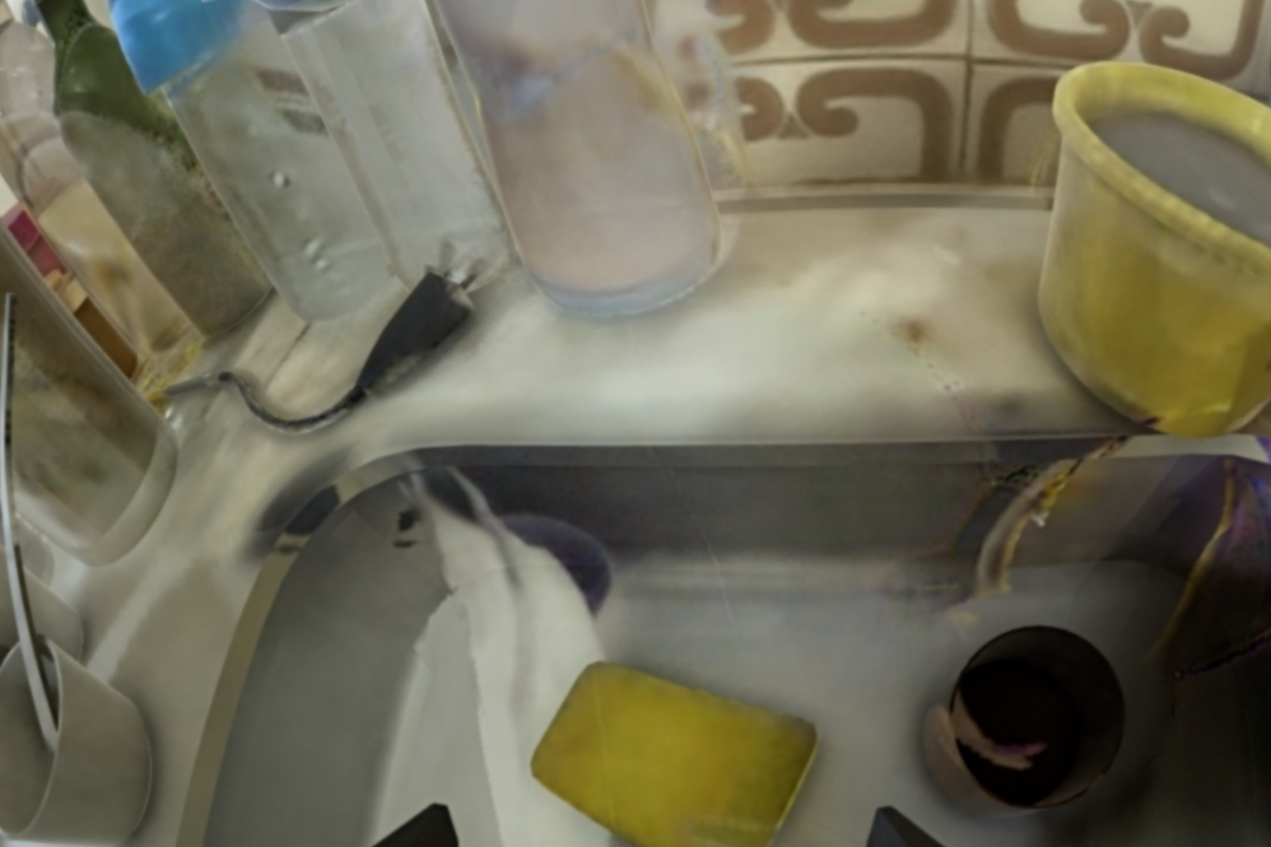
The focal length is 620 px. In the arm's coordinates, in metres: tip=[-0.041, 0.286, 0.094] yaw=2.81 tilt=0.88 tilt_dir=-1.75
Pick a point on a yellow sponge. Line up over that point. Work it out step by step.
Yellow sponge: pixel (703, 777)
Going straight down, the gripper lands at: (723, 831)
Error right in the picture ≈ -0.008 m
Error up in the picture ≈ 0.024 m
Picture right, in the arm's axes = (cos(yaw), sin(yaw)) = (cos(2.81), sin(2.81)) = (-0.946, 0.326)
Picture up, in the arm's axes = (-sin(yaw), cos(yaw)) = (-0.326, -0.946)
Move = error right × picture right + error up × picture up = -0.008 × (-0.946, 0.326) + 0.024 × (-0.326, -0.946) = (0.000, -0.025) m
New position = tip + move = (-0.041, 0.286) + (0.000, -0.025) = (-0.041, 0.261) m
Distance to move = √(0.000² + (-0.025)²) = 0.025 m
Lined up before moving (within 0.02 m)? 0.025 ≥ 0.02, so no
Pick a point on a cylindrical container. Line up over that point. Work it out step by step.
Cylindrical container: pixel (615, 152)
Going straight down, the gripper lands at: (723, 831)
Error right in the picture ≈ -0.007 m
Error up in the picture ≈ 0.174 m
Picture right, in the arm's axes = (cos(yaw), sin(yaw)) = (cos(2.81), sin(2.81)) = (-0.946, 0.326)
Picture up, in the arm's axes = (-sin(yaw), cos(yaw)) = (-0.326, -0.946)
Move = error right × picture right + error up × picture up = -0.007 × (-0.946, 0.326) + 0.174 × (-0.326, -0.946) = (-0.050, -0.167) m
New position = tip + move = (-0.041, 0.286) + (-0.050, -0.167) = (-0.091, 0.119) m
Distance to move = √((-0.050)² + (-0.167)²) = 0.174 m
Lined up before moving (within 0.02 m)? 0.174 ≥ 0.02, so no
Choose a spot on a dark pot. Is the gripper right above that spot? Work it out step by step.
Dark pot: pixel (1001, 711)
Going straight down, the gripper lands at: (723, 831)
Error right in the picture ≈ 0.123 m
Error up in the picture ≈ 0.038 m
Picture right, in the arm's axes = (cos(yaw), sin(yaw)) = (cos(2.81), sin(2.81)) = (-0.946, 0.326)
Picture up, in the arm's axes = (-sin(yaw), cos(yaw)) = (-0.326, -0.946)
Move = error right × picture right + error up × picture up = 0.123 × (-0.946, 0.326) + 0.038 × (-0.326, -0.946) = (-0.129, 0.004) m
New position = tip + move = (-0.041, 0.286) + (-0.129, 0.004) = (-0.170, 0.290) m
Distance to move = √((-0.129)² + 0.004²) = 0.129 m
Lined up (within 0.02 m)? 0.129 ≥ 0.02, so no
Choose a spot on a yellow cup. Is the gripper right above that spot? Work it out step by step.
Yellow cup: pixel (1242, 250)
Going straight down, the gripper lands at: (723, 831)
Error right in the picture ≈ 0.137 m
Error up in the picture ≈ 0.085 m
Picture right, in the arm's axes = (cos(yaw), sin(yaw)) = (cos(2.81), sin(2.81)) = (-0.946, 0.326)
Picture up, in the arm's axes = (-sin(yaw), cos(yaw)) = (-0.326, -0.946)
Move = error right × picture right + error up × picture up = 0.137 × (-0.946, 0.326) + 0.085 × (-0.326, -0.946) = (-0.157, -0.036) m
New position = tip + move = (-0.041, 0.286) + (-0.157, -0.036) = (-0.198, 0.250) m
Distance to move = √((-0.157)² + (-0.036)²) = 0.161 m
Lined up (within 0.02 m)? 0.161 ≥ 0.02, so no
